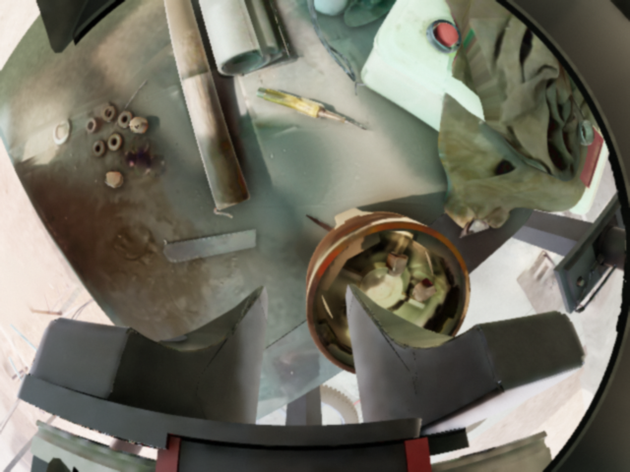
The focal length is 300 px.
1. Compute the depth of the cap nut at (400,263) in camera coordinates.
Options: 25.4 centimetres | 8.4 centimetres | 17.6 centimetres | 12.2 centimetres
25.4 centimetres
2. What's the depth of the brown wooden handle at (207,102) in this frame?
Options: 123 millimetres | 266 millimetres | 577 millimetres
266 millimetres
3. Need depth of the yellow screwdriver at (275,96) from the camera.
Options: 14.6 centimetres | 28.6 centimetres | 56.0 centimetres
28.6 centimetres
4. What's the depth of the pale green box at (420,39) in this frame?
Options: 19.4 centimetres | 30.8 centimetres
19.4 centimetres
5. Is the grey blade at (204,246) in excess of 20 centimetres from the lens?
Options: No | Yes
Yes
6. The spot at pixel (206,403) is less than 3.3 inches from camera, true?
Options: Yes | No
Yes
